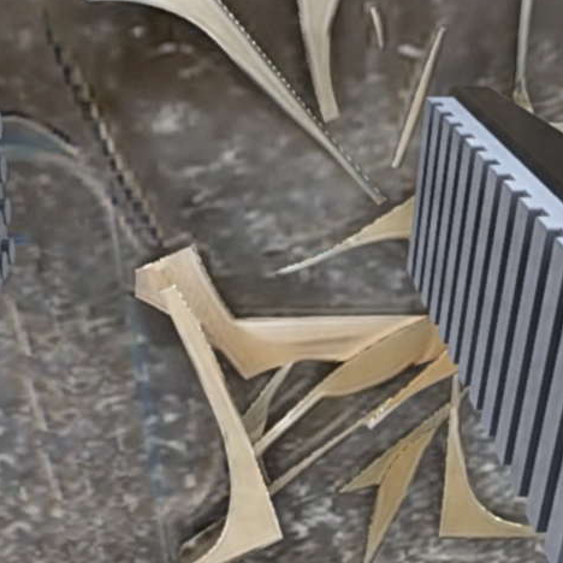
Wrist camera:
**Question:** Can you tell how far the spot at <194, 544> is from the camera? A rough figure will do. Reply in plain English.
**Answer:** Roughly 19 cm from the viewpoint.

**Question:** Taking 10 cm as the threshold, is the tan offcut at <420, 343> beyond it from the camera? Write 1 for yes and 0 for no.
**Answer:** 1

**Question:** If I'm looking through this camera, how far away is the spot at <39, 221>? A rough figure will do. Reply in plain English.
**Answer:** 16 cm, roughly.

